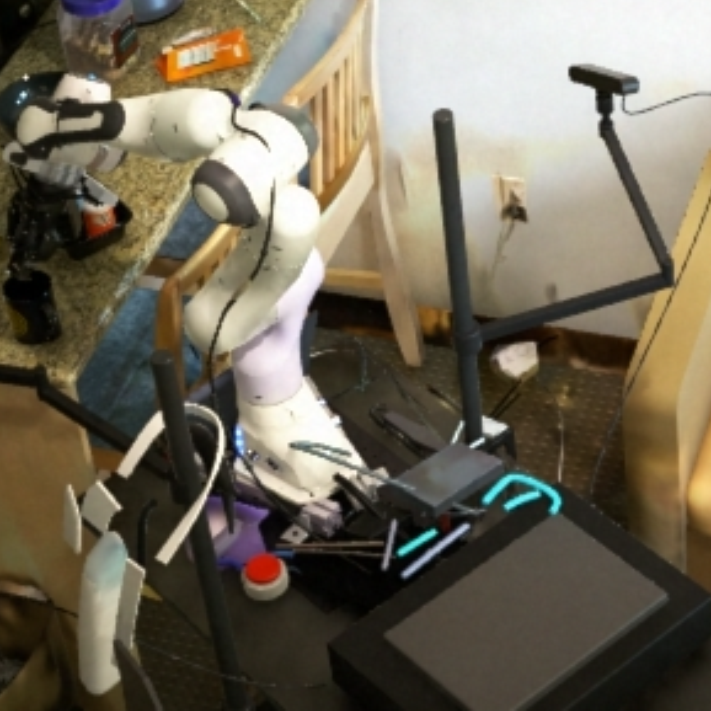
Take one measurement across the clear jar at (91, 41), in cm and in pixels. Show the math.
True span ≈ 14.0 cm
Edge pixels: (64, 47), (137, 31)
Span in the image = √((137 − 64)² + (47 − 31)²) = 75 px
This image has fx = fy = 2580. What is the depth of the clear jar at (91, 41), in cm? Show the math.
Depth = focal length × true span / span in the image = 2580 × 14.0 / 75 = 481.6 cm
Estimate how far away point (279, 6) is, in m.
5.052
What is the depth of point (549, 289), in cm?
548.3
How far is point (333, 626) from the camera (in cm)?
404.8
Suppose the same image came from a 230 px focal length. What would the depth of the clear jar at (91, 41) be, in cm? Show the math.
Depth = focal length × true span / span in the image = 230 × 14.0 / 75 = 42.9 cm
